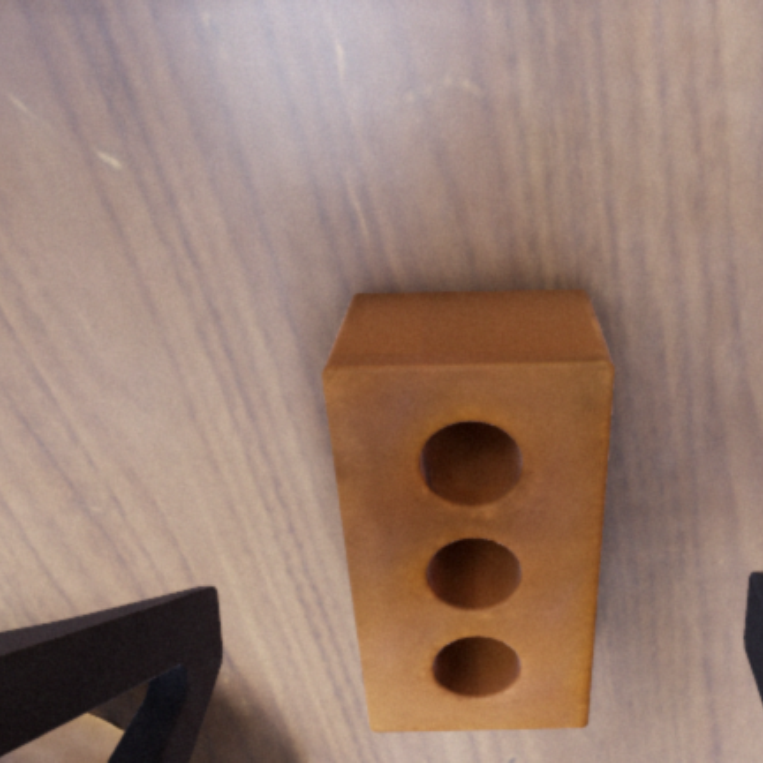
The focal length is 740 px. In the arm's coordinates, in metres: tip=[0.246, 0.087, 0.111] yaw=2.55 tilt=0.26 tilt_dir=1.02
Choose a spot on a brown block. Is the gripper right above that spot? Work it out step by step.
Brown block: at (456, 456)
Going straight down, the gripper lands at: (480, 511)
Offset right in the image ≈ -0.006 m
Offset up in the image ≈ 0.001 m
Image right, in the arm's axes = (cos(yaw), sin(yaw)) = (cos(2.55), sin(2.55)) = (-0.830, 0.558)
Image up, in the arm's axes = (-sin(yaw), cos(yaw)) = (-0.558, -0.830)
Move = offset right · image right + offset up · image up = -0.006 · (-0.830, 0.558) + 0.001 · (-0.558, -0.830) = (0.004, -0.004) m
Goal = tip + move = (0.246, 0.087) + (0.004, -0.004) = (0.250, 0.083) m
Distance to move = √(0.004² + (-0.004)²) = 0.006 m
Lined up (within 0.02 m)? 0.006 < 0.02, so yes
